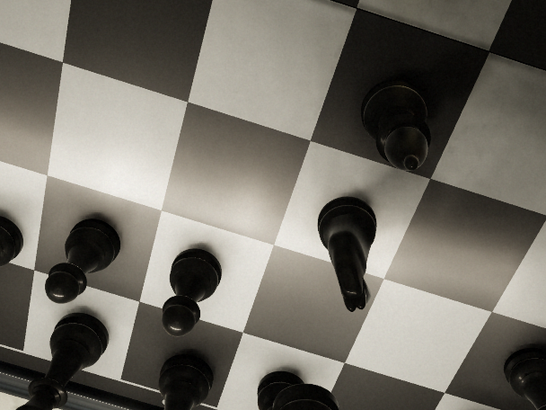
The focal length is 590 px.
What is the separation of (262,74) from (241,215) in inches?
1.31

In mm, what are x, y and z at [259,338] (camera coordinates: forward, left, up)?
(150, 4, -34)

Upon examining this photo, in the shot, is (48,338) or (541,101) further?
(48,338)

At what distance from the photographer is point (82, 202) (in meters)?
0.14

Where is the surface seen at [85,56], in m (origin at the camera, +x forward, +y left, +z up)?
(0.122, 0.039, 0.031)

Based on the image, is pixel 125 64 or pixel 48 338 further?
pixel 48 338

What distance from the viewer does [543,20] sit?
0.370ft

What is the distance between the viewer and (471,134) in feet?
0.40

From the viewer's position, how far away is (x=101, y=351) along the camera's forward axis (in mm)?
149

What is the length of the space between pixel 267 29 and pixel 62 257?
75 millimetres

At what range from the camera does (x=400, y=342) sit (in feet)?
0.48

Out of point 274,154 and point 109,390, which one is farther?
point 109,390

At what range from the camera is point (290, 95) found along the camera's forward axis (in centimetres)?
12.2

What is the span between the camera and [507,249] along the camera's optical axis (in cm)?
13.4

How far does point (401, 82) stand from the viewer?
0.383 feet

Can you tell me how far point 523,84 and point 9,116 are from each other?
109 mm

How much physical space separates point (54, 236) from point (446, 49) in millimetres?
99

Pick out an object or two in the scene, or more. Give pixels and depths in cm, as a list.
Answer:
- black chess bishop (406, 111): 10.9 cm
- black chess pawn (193, 283): 13.2 cm
